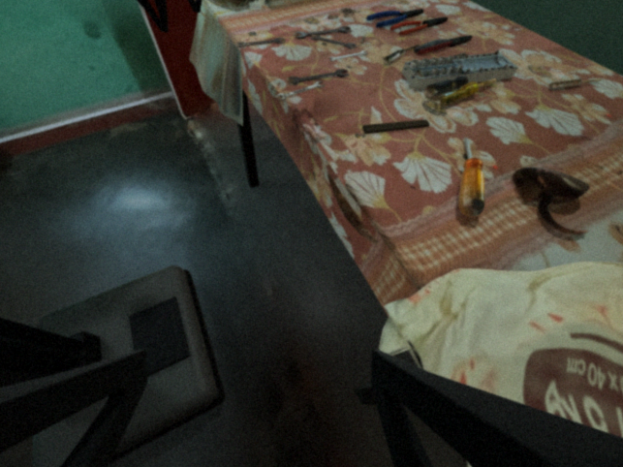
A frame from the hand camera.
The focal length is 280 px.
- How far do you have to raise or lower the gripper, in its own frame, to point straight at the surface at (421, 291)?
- Down: 4.2 centimeters.
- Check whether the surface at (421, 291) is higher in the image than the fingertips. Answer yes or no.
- Yes.
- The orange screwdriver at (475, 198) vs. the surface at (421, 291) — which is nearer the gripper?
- The surface at (421, 291).
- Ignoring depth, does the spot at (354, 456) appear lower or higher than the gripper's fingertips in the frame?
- Lower.
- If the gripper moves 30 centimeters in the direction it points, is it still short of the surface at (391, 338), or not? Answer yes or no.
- No.
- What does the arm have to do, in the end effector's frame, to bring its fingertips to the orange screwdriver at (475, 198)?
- Right: 24.1 centimeters, then up: 5.5 centimeters, then forward: 24.1 centimeters.
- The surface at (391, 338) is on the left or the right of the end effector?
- Right.
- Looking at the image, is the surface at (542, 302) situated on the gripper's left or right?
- Right.
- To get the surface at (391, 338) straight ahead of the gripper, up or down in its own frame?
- Down.
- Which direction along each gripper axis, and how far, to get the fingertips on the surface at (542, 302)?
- Right: 21.8 centimeters, then down: 2.4 centimeters, then forward: 11.5 centimeters.
